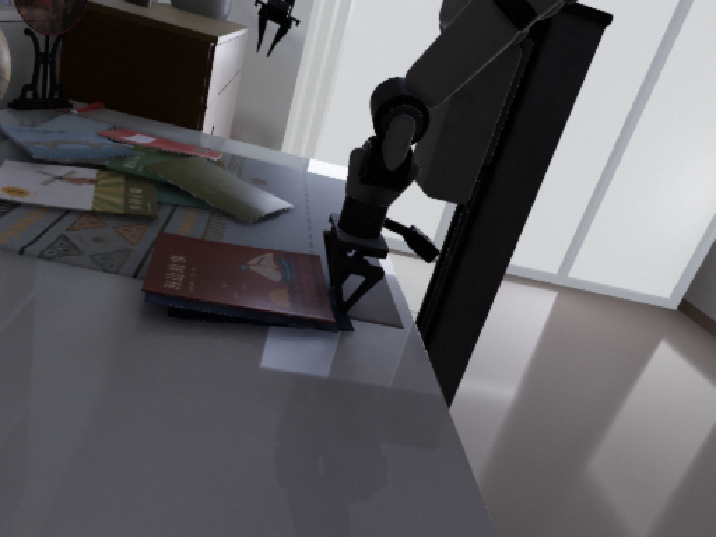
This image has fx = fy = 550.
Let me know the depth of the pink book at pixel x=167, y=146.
1.207 m
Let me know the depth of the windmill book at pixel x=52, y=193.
0.820 m
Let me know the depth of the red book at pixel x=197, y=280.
0.671 m
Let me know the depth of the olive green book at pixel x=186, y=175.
1.003 m
